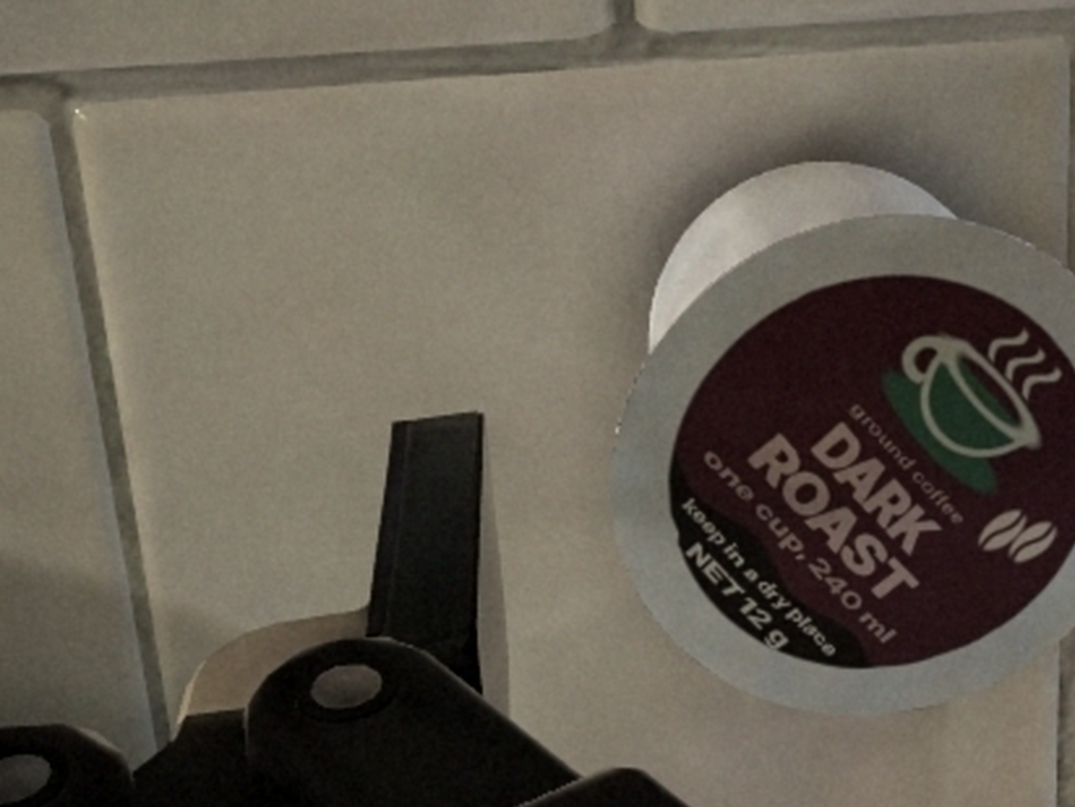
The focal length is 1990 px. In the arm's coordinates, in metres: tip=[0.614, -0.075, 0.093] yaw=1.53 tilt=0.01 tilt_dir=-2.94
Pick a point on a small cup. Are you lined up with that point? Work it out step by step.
Small cup: pixel (812, 518)
Where the gripper would land: (873, 386)
Offset right in the image ≈ -0.006 m
Offset up in the image ≈ -0.013 m
Image right, in the arm's axes = (cos(yaw), sin(yaw)) = (cos(1.53), sin(1.53)) = (0.041, 0.999)
Image up, in the arm's axes = (-sin(yaw), cos(yaw)) = (-0.999, 0.041)
Move = offset right · image right + offset up · image up = -0.006 · (0.041, 0.999) + (-0.013) · (-0.999, 0.041) = (0.013, -0.007) m
Target = tip + move = (0.614, -0.075) + (0.013, -0.007) = (0.627, -0.082) m
Length of the move = √(0.013² + (-0.007)²) = 0.015 m
Lined up (within 0.02 m)? 0.015 < 0.02, so yes
